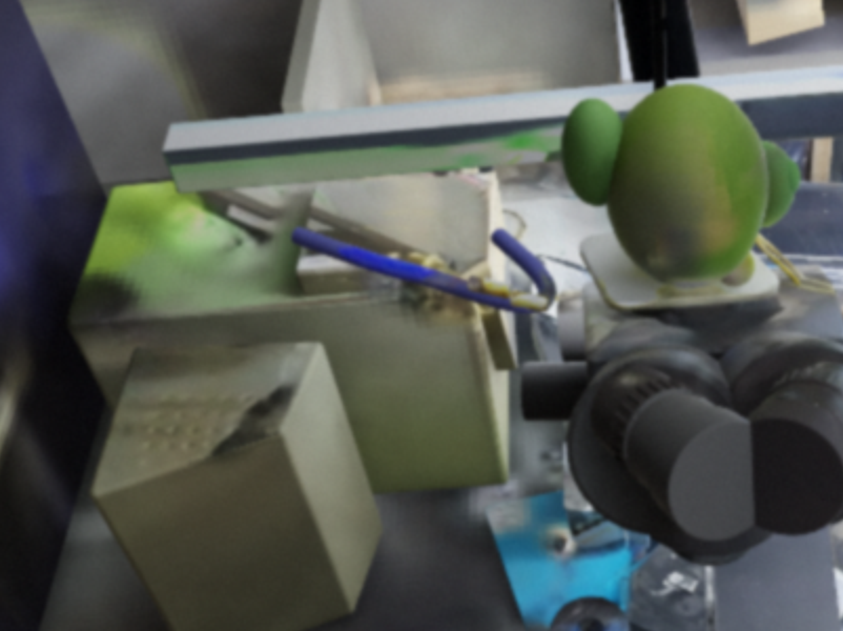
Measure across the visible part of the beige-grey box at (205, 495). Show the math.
Physical size ≈ 15.0 cm
Endpoints: (109, 528), (356, 445)
Apparent size = √((356 - 109)² + (528 - 445)²) = 261 px
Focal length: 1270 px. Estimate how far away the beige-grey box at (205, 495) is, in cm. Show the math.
Distance = focal length · physical size / apparent size = 1270 · 15.0 / 261 = 73.0 cm
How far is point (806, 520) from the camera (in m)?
0.420
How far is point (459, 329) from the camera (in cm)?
73.7
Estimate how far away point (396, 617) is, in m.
0.779
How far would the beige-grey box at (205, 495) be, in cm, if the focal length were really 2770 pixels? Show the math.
Distance = focal length · physical size / apparent size = 2770 · 15.0 / 261 = 159.2 cm
